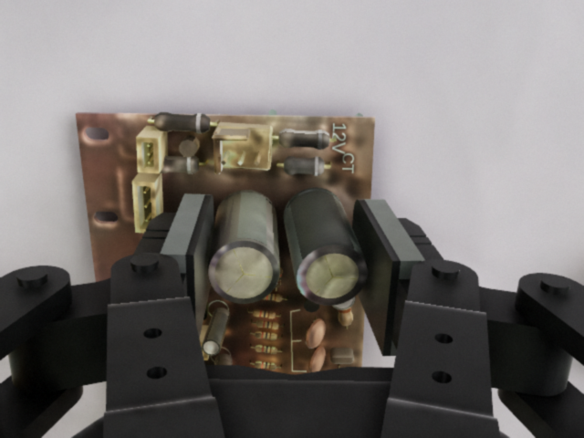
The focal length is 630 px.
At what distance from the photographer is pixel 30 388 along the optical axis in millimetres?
110

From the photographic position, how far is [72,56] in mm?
160

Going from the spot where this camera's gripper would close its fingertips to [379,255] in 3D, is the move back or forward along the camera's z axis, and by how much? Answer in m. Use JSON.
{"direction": "back", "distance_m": 0.023}

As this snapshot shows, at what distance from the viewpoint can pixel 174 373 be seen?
0.255 feet

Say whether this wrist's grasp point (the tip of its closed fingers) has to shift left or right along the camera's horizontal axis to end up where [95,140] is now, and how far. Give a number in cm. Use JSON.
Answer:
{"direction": "left", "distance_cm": 5.0}

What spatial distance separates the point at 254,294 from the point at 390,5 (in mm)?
79

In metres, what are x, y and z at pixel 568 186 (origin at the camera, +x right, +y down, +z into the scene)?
(0.077, -0.009, 0.176)

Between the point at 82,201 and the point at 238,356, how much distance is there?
6.4 cm

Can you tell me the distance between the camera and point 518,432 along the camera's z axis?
21.0 centimetres

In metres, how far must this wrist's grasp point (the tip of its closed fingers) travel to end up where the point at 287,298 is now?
0.031

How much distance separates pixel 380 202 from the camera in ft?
0.497

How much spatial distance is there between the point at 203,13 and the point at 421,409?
119 millimetres

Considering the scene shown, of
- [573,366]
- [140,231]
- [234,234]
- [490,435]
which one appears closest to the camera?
[490,435]

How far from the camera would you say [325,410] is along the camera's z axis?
0.081 meters

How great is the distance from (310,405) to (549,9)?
0.124 m

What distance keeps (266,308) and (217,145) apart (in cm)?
5.4

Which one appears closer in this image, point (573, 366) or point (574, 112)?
point (574, 112)

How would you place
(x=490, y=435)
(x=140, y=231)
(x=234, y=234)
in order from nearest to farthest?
(x=490, y=435) < (x=234, y=234) < (x=140, y=231)

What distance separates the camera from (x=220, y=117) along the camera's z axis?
0.161 meters

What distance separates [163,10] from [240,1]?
0.063 ft

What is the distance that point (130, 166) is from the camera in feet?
0.548

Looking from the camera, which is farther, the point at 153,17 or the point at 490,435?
the point at 153,17

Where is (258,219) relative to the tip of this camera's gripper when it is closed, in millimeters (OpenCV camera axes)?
(-6, -5, -5)

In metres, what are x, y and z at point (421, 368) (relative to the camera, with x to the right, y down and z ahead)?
(0.016, 0.019, 0.080)

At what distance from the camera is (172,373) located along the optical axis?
0.078m

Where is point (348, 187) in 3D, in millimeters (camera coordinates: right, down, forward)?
(15, -8, 168)
